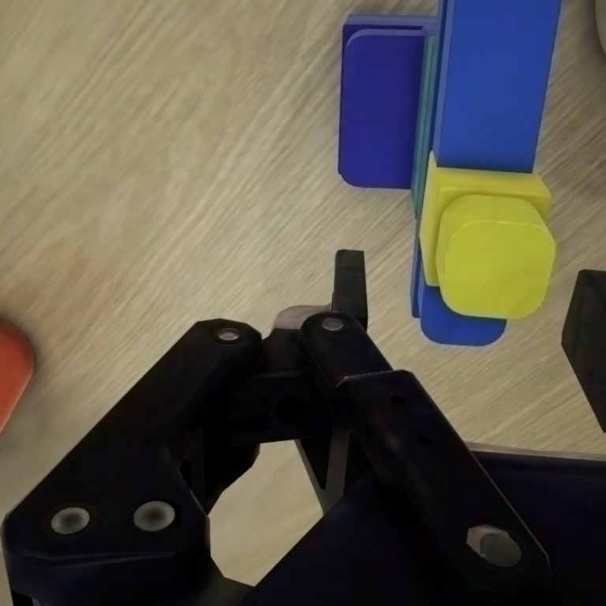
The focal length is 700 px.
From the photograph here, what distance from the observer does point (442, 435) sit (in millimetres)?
94

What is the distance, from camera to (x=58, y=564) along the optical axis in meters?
0.078

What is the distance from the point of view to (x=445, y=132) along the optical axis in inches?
8.07

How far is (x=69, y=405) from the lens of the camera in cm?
45.7

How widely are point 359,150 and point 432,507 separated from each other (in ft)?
0.726

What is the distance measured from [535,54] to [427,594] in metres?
0.161

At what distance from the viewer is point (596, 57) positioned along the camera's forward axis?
1.086ft

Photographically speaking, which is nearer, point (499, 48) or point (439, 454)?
point (439, 454)

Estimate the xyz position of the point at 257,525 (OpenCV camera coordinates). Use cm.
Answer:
(-3.2, 15.7, 49.1)

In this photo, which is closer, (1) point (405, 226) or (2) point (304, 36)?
(2) point (304, 36)

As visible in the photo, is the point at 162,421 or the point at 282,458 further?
the point at 282,458

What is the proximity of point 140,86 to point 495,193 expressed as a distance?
228 mm

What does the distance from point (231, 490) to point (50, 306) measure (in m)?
0.173

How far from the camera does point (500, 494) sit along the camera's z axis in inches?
3.35

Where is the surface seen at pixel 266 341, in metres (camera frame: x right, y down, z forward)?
(-0.007, 0.007, 0.132)

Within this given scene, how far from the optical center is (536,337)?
40.2 centimetres

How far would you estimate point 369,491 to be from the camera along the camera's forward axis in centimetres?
9.5
